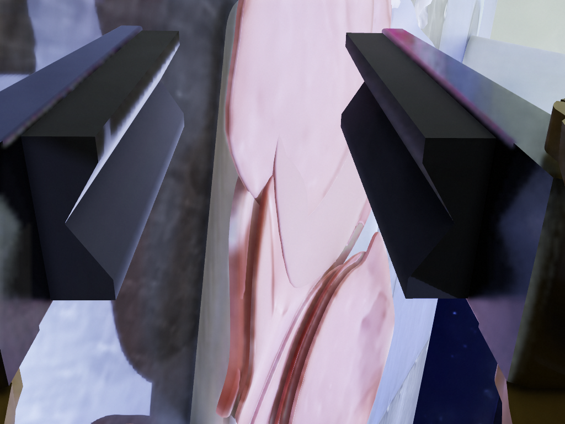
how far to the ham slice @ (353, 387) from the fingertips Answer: ~21.5 cm
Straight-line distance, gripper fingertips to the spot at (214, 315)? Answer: ~10.8 cm
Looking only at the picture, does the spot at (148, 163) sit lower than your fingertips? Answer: yes
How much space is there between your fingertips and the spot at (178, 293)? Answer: ~10.1 cm
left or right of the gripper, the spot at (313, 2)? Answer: right
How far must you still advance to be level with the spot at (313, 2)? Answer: ~6.7 cm
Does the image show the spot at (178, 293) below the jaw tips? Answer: yes
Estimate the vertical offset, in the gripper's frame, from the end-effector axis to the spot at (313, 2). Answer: 0.8 cm up
